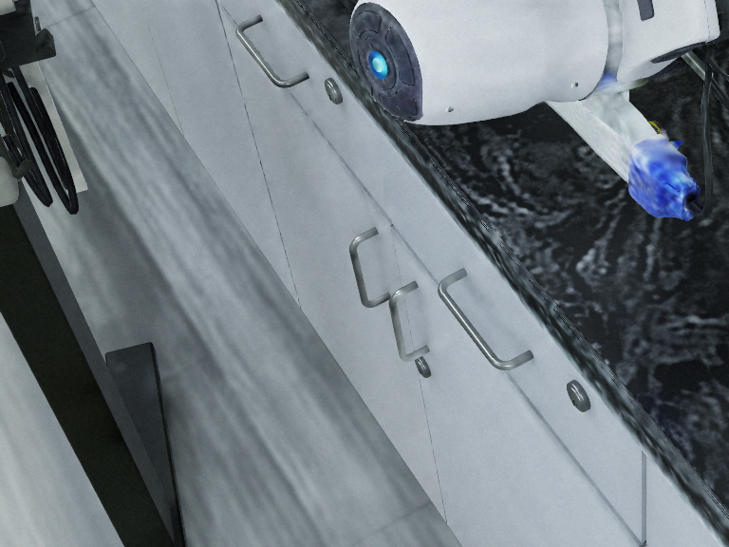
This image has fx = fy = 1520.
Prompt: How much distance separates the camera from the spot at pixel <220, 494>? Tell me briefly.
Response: Maybe 204 centimeters.

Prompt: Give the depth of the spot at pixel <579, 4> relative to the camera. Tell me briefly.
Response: It's roughly 87 centimeters from the lens.

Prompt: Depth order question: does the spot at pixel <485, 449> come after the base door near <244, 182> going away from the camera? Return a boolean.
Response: false

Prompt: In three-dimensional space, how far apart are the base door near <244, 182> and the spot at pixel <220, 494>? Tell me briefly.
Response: Best guess: 42 centimeters.

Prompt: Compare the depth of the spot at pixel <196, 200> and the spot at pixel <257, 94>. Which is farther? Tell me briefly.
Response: I think the spot at pixel <196, 200>.

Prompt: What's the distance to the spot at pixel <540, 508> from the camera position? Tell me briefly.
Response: I'd estimate 139 centimeters.

